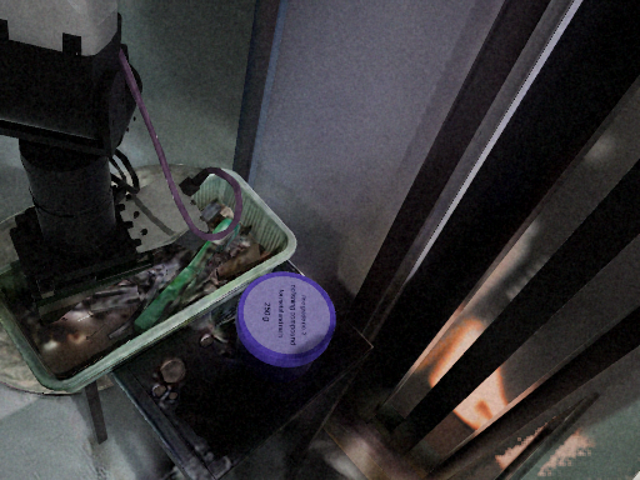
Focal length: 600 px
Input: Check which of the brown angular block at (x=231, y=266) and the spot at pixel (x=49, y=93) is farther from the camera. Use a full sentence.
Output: Out of the brown angular block at (x=231, y=266) and the spot at pixel (x=49, y=93), the one further from the camera is the brown angular block at (x=231, y=266).
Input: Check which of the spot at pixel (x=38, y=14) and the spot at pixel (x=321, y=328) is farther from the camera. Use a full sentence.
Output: Out of the spot at pixel (x=38, y=14) and the spot at pixel (x=321, y=328), the one further from the camera is the spot at pixel (x=321, y=328).
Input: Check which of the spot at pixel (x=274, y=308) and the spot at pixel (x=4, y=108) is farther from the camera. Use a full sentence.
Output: Out of the spot at pixel (x=274, y=308) and the spot at pixel (x=4, y=108), the one further from the camera is the spot at pixel (x=274, y=308).
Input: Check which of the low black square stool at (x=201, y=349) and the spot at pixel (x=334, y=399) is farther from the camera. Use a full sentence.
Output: Out of the low black square stool at (x=201, y=349) and the spot at pixel (x=334, y=399), the one further from the camera is the spot at pixel (x=334, y=399).
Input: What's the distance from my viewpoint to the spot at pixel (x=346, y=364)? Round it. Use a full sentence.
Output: From the viewpoint of this photo, the spot at pixel (x=346, y=364) is 63 centimeters away.
